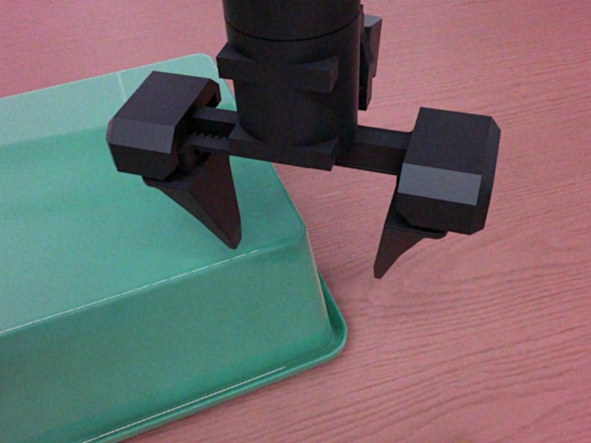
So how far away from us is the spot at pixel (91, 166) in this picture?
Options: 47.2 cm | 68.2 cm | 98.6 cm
47.2 cm

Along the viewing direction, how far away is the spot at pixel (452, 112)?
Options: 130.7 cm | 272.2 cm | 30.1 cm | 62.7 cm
30.1 cm

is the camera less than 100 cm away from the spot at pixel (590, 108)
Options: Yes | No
Yes

